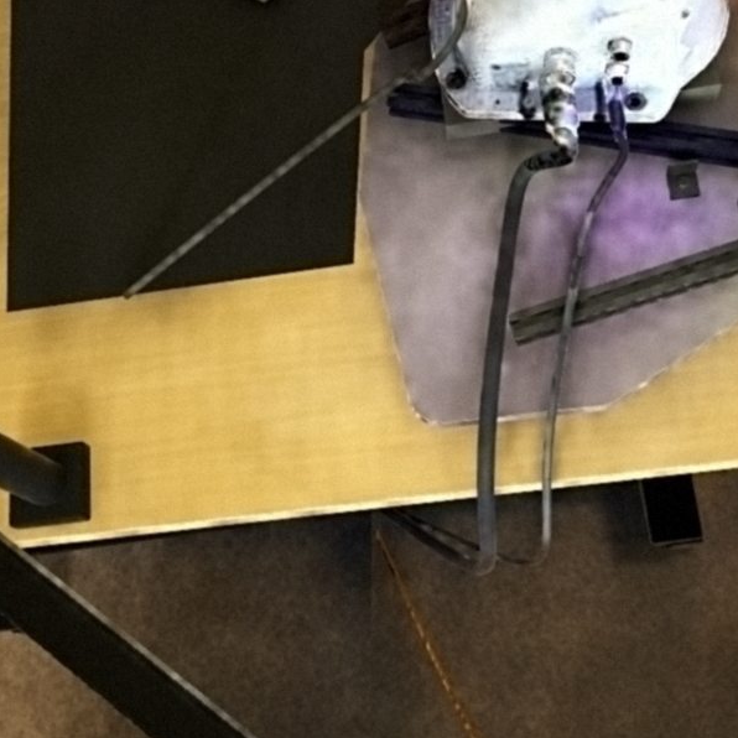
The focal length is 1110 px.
Q1. At what distance from the camera does the spot at pixel column 474, row 66 appear?
A1. 81.3 centimetres

Q2. nearer the camera? the spot at pixel column 619, row 571 or the spot at pixel column 243, row 15
A2. the spot at pixel column 243, row 15

Q3. What's the camera depth reading for the spot at pixel column 276, row 105?
A3. 92.1 centimetres

Q4. Camera distance of the spot at pixel column 526, row 134?
A4. 86.4 centimetres

Q5. distance camera the spot at pixel column 666, row 680
A5. 144.4 centimetres

Q6. Depth estimate for the spot at pixel column 188, row 594, please.
A6. 157.0 centimetres

